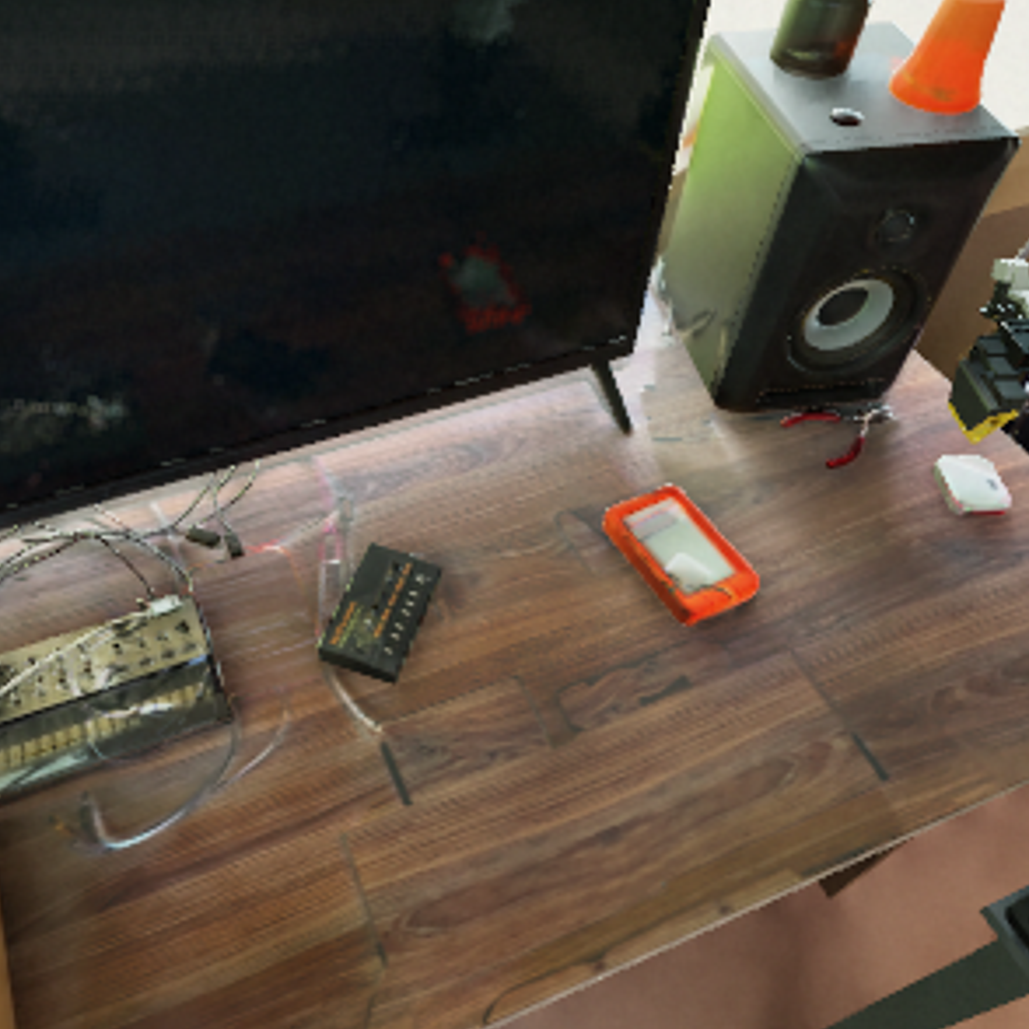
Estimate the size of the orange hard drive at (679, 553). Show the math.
True span ≈ 12.7 cm
Edges: (634, 500), (726, 608)
Span in the image = sqrt((726 - 634)^2 + (608 - 500)^2) = 142 px
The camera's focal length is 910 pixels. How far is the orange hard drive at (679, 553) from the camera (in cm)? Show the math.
Distance = focal length * true span / span in the image = 910 * 12.7 / 142 = 81.4 cm
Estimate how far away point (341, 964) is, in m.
0.597
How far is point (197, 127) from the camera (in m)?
0.585
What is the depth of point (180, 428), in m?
0.757
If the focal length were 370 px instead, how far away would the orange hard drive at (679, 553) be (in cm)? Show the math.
Distance = focal length * true span / span in the image = 370 * 12.7 / 142 = 33.1 cm
